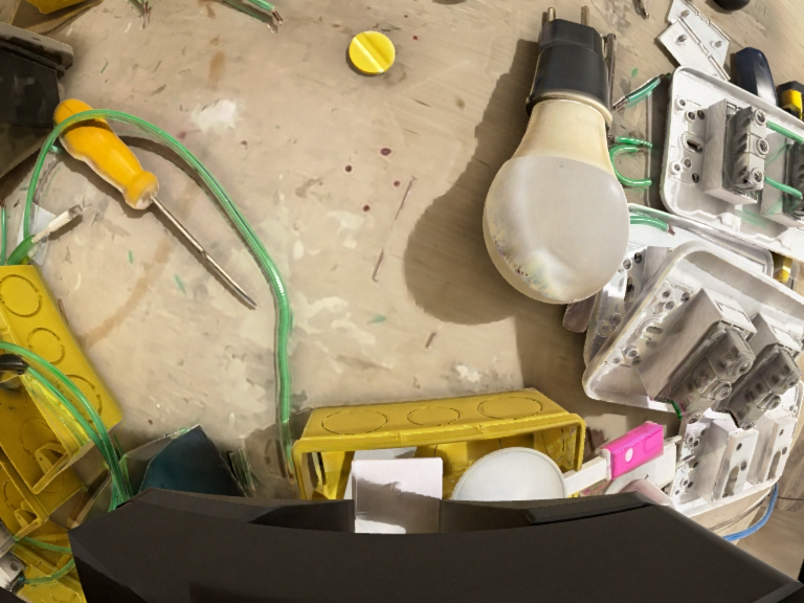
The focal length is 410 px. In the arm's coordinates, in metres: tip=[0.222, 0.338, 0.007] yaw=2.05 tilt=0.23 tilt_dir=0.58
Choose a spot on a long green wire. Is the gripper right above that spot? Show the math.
Long green wire: at (63, 126)
Where the gripper would land: (395, 428)
Error right in the picture ≈ -0.150 m
Error up in the picture ≈ 0.140 m
Picture right, in the arm's axes = (cos(yaw), sin(yaw)) = (cos(2.05), sin(2.05)) = (-0.461, 0.887)
Picture up, in the arm's axes = (-sin(yaw), cos(yaw)) = (-0.887, -0.461)
Move = error right * picture right + error up * picture up = -0.150 * (-0.461, 0.887) + 0.140 * (-0.887, -0.461) = (-0.055, -0.198) m
New position = tip + move = (0.222, 0.338) + (-0.055, -0.198) = (0.167, 0.140) m
Length of the move = sqrt((-0.055)^2 + (-0.198)^2) = 0.205 m
Lined up (within 0.02 m)? 0.205 >= 0.02, so no
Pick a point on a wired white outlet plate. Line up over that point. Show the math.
Wired white outlet plate: at (734, 183)
Where the gripper would land: (395, 428)
Error right in the picture ≈ 0.154 m
Error up in the picture ≈ 0.113 m
Picture right, in the arm's axes = (cos(yaw), sin(yaw)) = (cos(2.05), sin(2.05)) = (-0.461, 0.887)
Picture up, in the arm's axes = (-sin(yaw), cos(yaw)) = (-0.887, -0.461)
Move = error right * picture right + error up * picture up = 0.154 * (-0.461, 0.887) + 0.113 * (-0.887, -0.461) = (-0.171, 0.085) m
New position = tip + move = (0.222, 0.338) + (-0.171, 0.085) = (0.051, 0.423) m
Length of the move = sqrt((-0.171)^2 + 0.085^2) = 0.191 m
Lined up before moving (within 0.02 m)? 0.191 >= 0.02, so no
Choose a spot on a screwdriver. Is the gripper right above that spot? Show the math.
Screwdriver: at (93, 141)
Where the gripper would land: (395, 428)
Error right in the picture ≈ -0.136 m
Error up in the picture ≈ 0.131 m
Picture right, in the arm's axes = (cos(yaw), sin(yaw)) = (cos(2.05), sin(2.05)) = (-0.461, 0.887)
Picture up, in the arm's axes = (-sin(yaw), cos(yaw)) = (-0.887, -0.461)
Move = error right * picture right + error up * picture up = -0.136 * (-0.461, 0.887) + 0.131 * (-0.887, -0.461) = (-0.054, -0.181) m
New position = tip + move = (0.222, 0.338) + (-0.054, -0.181) = (0.168, 0.157) m
Length of the move = sqrt((-0.054)^2 + (-0.181)^2) = 0.189 m
Lined up (within 0.02 m)? 0.189 >= 0.02, so no
